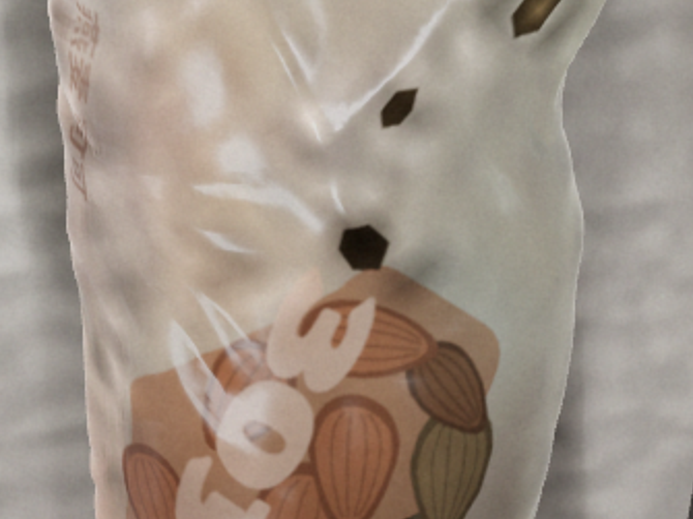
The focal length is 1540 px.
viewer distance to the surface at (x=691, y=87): 17.5 centimeters.
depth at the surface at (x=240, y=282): 14.7 centimeters.
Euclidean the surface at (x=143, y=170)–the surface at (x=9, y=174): 3.8 centimeters.
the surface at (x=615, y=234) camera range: 18.5 centimeters.
